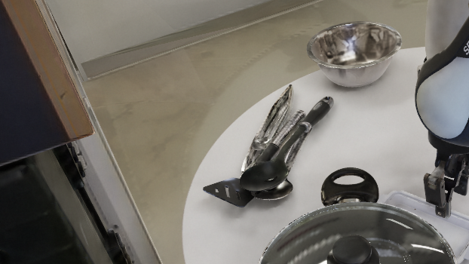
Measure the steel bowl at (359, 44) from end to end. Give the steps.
True size ≈ 18.0 cm
Edge pixels: (307, 53), (394, 53)
Size in pixels = 394 − 307 = 87 px
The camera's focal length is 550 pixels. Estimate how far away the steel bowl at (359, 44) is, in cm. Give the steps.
Distance from the camera = focal length × true size / size in pixels = 550 × 18.0 / 87 = 113.8 cm
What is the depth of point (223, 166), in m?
1.033
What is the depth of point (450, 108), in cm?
52.2
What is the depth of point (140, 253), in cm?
145.7
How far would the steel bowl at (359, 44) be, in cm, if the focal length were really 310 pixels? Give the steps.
Distance from the camera = focal length × true size / size in pixels = 310 × 18.0 / 87 = 64.1 cm
